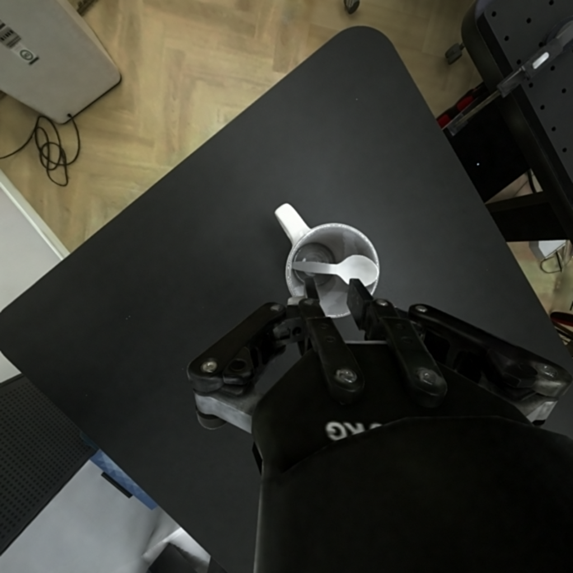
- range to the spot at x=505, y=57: 268 millimeters
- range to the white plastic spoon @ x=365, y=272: 221 millimeters
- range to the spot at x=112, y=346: 341 millimeters
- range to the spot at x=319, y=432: 62 millimeters
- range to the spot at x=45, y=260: 936 millimeters
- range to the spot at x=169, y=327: 339 millimeters
